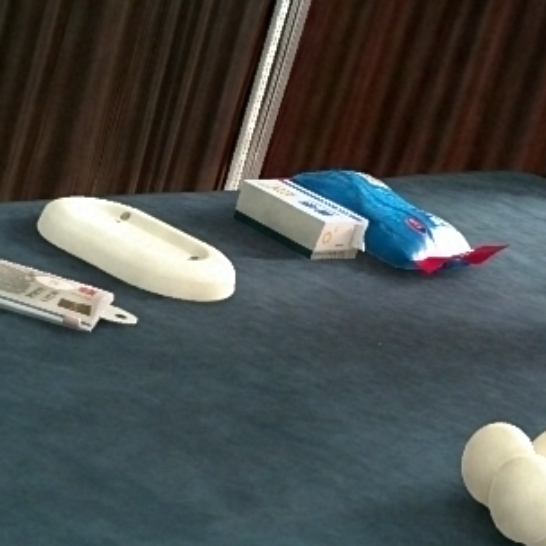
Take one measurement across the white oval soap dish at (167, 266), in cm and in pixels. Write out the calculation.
Physical span ≈ 15.9 cm
Edge pixels: (48, 204), (229, 294)
Apparent span = √((229 - 48)² + (294 - 204)²) = 202 px
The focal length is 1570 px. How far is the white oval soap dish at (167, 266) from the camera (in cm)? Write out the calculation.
Depth = focal length · physical span / apparent span = 1570 · 15.9 / 202 = 123.6 cm
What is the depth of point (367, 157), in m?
2.039
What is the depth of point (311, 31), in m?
2.050
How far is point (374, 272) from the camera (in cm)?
134.3
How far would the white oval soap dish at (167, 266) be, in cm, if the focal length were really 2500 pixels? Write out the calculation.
Depth = focal length · physical span / apparent span = 2500 · 15.9 / 202 = 196.8 cm
